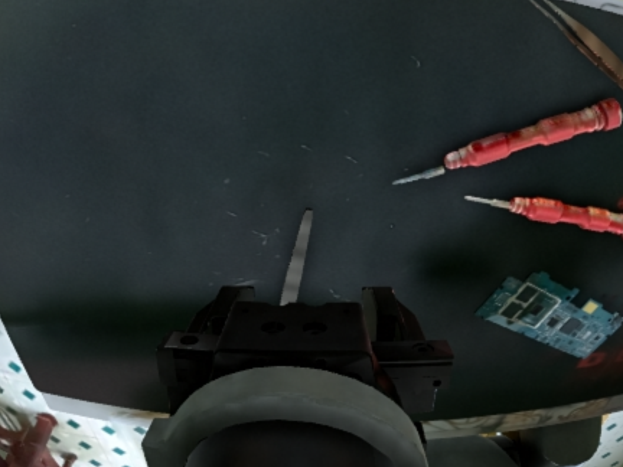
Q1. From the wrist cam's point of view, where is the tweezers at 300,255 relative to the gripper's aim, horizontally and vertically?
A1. Left: 3 millimeters and up: 5 millimeters.

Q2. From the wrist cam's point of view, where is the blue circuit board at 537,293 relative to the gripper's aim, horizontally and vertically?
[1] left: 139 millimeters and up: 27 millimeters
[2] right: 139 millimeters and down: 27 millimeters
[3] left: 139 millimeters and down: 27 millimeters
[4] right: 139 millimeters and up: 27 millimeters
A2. 2

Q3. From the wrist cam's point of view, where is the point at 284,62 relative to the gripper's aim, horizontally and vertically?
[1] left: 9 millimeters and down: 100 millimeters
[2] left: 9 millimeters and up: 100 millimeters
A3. 2

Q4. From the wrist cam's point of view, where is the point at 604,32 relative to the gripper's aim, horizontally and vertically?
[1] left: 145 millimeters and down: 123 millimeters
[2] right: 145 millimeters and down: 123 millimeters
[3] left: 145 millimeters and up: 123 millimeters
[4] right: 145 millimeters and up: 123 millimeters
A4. 4

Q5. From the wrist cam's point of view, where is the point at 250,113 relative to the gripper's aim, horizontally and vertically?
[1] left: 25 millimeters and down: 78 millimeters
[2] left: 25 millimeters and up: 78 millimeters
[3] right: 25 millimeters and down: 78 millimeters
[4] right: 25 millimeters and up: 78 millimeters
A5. 2

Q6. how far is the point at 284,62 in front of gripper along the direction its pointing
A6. 10 millimeters.

